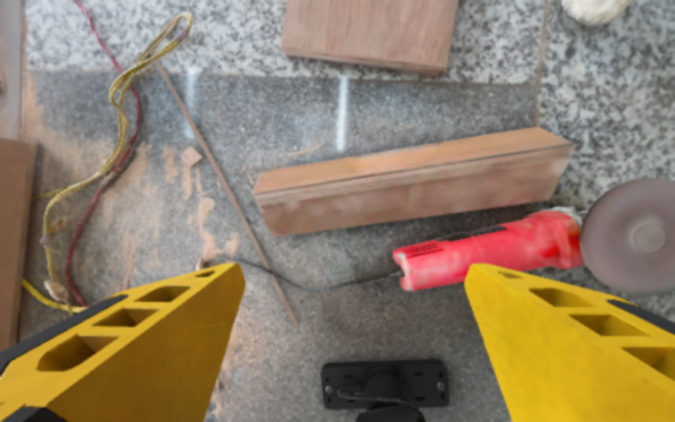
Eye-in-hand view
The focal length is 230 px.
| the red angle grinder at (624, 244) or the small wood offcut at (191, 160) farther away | small wood offcut |
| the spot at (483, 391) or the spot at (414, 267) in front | spot at (414, 267) |
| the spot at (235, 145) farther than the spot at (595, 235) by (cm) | 13.1 |
